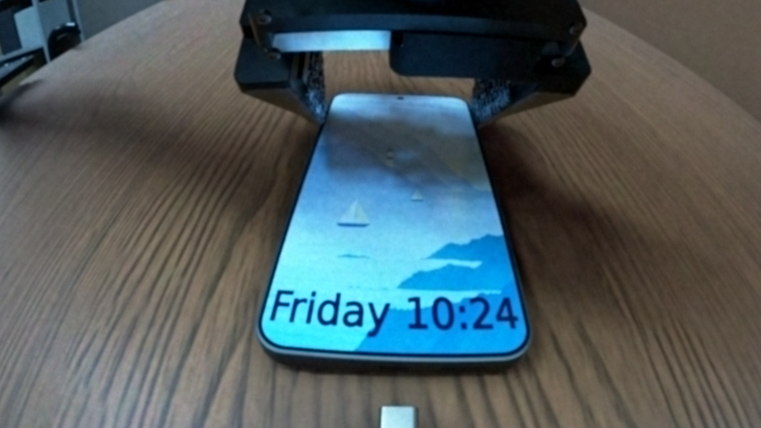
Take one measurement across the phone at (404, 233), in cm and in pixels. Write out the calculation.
True size ≈ 7.5 cm
Endpoints: (283, 229), (509, 237)
Size in the image = √((509 - 283)² + (237 - 229)²) = 226 px
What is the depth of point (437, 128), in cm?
18.8
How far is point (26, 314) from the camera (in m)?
0.101
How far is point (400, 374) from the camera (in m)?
0.101
